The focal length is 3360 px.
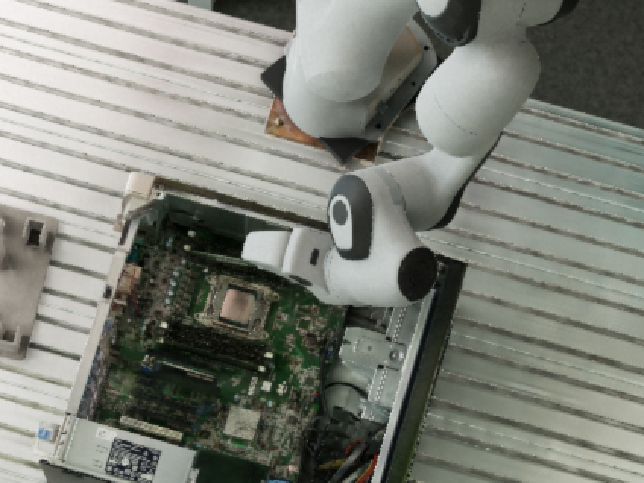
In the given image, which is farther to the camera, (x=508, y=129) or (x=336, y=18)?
(x=508, y=129)

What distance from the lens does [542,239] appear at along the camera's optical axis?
4.620 m

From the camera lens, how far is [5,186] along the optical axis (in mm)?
4622

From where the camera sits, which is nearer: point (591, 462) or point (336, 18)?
point (336, 18)

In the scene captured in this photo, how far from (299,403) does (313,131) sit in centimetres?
38.3

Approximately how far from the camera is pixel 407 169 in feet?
14.165

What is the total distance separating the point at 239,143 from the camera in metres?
4.662

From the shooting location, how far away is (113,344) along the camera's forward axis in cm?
446.1

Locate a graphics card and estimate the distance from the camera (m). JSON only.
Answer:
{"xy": [189, 380], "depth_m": 4.457}

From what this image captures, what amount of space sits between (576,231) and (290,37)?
483 millimetres

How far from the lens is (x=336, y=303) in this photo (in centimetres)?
437.4

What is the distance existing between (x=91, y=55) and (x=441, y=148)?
0.735 meters

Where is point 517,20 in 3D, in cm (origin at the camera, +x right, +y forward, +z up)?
(23.4, 404.1, 26.5)

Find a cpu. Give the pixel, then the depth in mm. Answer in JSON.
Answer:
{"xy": [234, 309], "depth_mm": 4547}

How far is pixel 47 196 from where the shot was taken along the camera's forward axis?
461.9cm

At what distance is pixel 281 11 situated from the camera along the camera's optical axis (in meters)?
5.557

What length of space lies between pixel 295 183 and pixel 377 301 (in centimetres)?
38.9

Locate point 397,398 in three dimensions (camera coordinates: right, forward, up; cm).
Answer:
(9.8, 436.9, -20.4)
